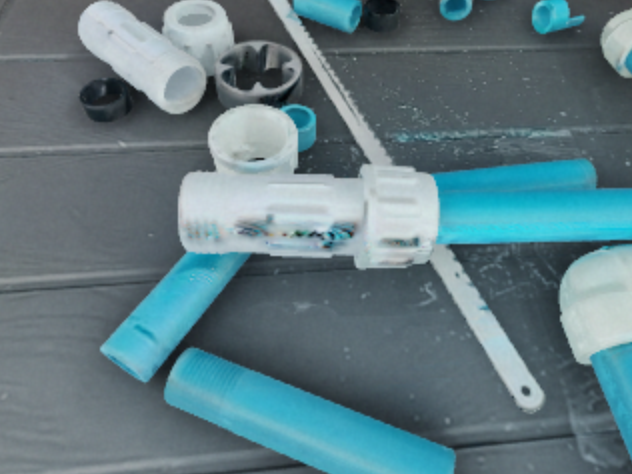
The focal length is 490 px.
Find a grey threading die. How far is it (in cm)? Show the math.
Pixel: (229, 61)
Edge pixels: (214, 75), (302, 75)
Span in pixels = 302 - 214 = 88 px
Actual span ≈ 4.8 cm
Distance from the camera = focal length × actual span / span in pixels = 490 × 4.8 / 88 = 26.7 cm
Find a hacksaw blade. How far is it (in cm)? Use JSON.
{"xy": [469, 301], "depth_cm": 21.6}
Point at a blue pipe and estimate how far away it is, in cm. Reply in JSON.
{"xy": [287, 413], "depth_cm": 16.6}
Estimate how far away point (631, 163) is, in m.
0.274
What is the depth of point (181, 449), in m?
0.177
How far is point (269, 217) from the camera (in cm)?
17.6
